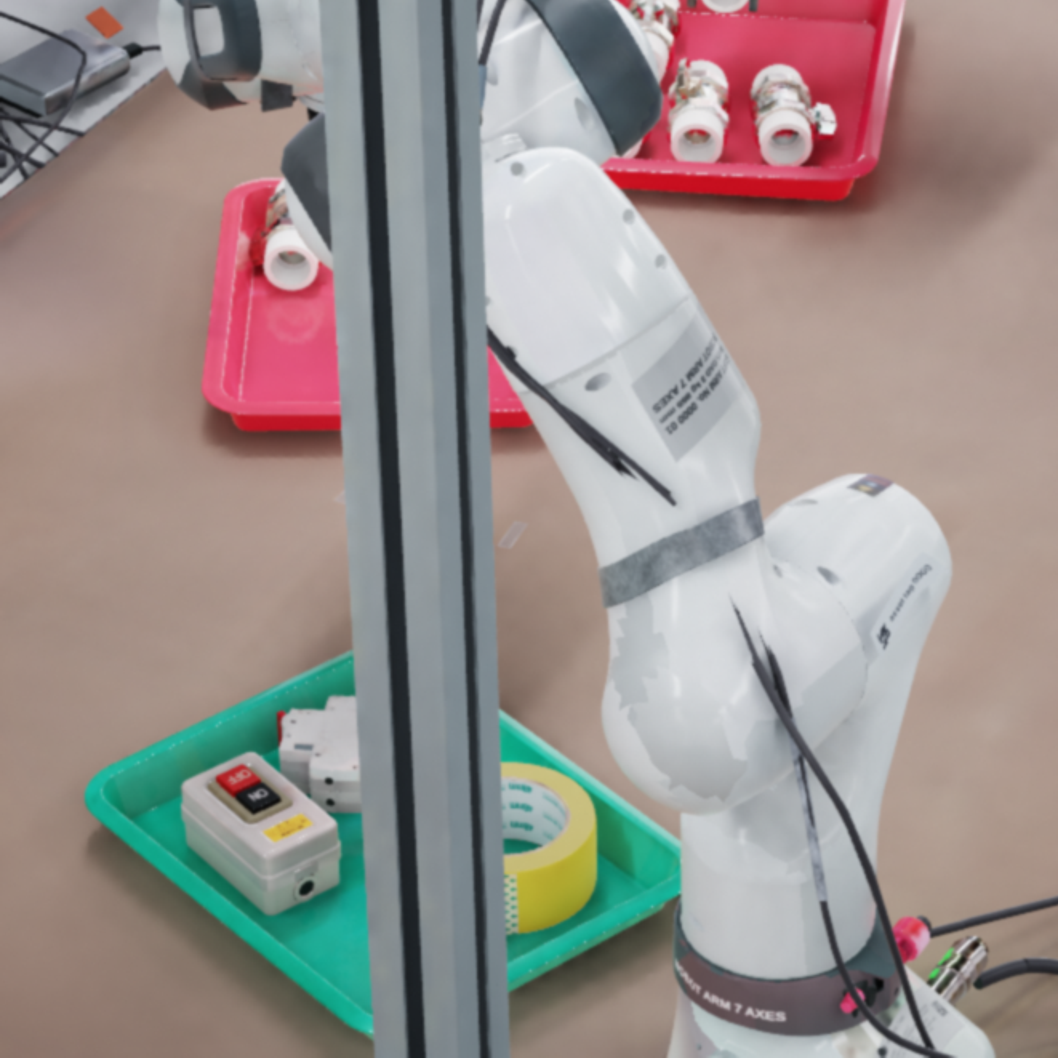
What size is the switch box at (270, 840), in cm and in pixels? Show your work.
Real size ≈ 11.1 cm
Opposite edges: (197, 775), (326, 891)
Apparent size = √((326 - 197)² + (891 - 775)²) = 173 px
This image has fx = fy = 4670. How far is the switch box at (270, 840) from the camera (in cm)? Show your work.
Depth = focal length · real size / apparent size = 4670 · 11.1 / 173 = 299.6 cm
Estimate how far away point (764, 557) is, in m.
2.480
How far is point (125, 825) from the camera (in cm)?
293.6
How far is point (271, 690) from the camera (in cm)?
305.3
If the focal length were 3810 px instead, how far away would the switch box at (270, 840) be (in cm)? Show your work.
Depth = focal length · real size / apparent size = 3810 · 11.1 / 173 = 244.5 cm
